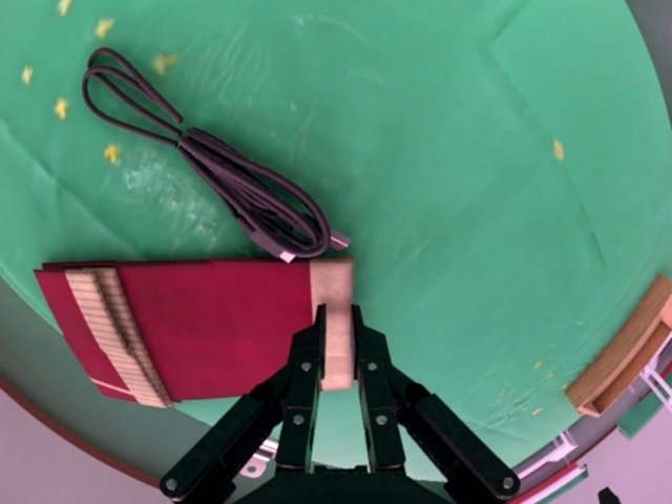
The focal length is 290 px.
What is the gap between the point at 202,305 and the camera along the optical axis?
17.1cm

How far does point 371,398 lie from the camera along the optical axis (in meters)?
0.104

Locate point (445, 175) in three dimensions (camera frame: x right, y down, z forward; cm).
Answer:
(6.5, -4.5, 15.9)

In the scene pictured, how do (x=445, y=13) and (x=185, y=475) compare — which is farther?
(x=445, y=13)

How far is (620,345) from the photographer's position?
25.9 centimetres

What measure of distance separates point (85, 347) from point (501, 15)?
387 mm

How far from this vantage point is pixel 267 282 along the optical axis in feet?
0.540

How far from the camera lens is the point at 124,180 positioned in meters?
0.140

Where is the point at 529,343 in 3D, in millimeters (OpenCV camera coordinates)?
(195, 92, 238)

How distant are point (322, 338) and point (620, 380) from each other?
624 mm

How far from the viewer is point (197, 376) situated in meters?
0.200

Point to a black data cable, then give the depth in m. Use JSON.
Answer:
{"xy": [258, 198], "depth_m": 0.138}

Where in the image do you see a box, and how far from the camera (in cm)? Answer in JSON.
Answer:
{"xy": [616, 372], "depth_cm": 33.1}

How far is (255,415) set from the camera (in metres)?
0.093

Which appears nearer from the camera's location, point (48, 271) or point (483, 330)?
point (48, 271)

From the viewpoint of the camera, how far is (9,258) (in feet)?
0.480

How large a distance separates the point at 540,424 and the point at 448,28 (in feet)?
1.837

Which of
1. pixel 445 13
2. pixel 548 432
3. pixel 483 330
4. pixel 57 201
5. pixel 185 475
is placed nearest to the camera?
pixel 185 475

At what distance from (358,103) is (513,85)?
102 mm
